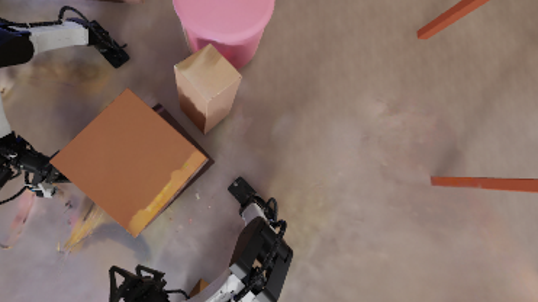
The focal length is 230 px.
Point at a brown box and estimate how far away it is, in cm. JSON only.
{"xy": [118, 163], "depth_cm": 58.6}
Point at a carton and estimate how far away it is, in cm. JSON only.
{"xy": [202, 86], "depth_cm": 59.5}
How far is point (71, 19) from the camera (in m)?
0.689
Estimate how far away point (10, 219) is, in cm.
74.5
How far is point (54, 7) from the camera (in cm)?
86.0
